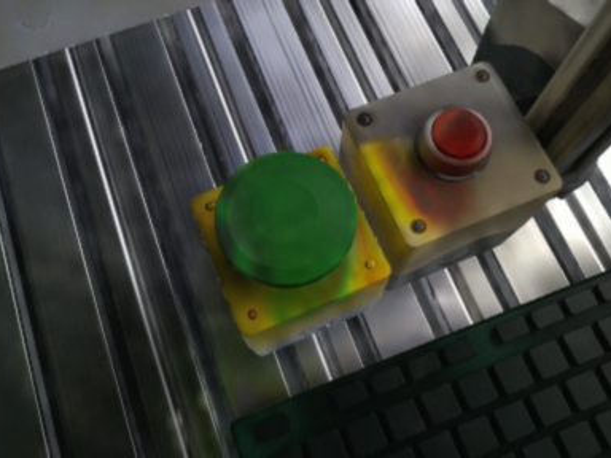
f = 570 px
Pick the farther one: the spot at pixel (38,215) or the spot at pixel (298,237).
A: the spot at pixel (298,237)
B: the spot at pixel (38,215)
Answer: B
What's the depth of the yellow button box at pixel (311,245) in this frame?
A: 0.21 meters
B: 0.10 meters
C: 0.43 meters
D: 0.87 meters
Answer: A
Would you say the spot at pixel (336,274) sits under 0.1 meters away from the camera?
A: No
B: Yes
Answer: A
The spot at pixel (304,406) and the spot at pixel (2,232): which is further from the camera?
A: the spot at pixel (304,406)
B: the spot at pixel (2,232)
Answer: B
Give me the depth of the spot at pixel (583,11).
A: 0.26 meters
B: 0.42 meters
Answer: A
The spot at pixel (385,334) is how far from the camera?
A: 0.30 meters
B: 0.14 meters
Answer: A
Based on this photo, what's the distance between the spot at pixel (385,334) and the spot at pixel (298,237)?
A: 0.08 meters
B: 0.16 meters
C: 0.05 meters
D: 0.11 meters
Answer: D
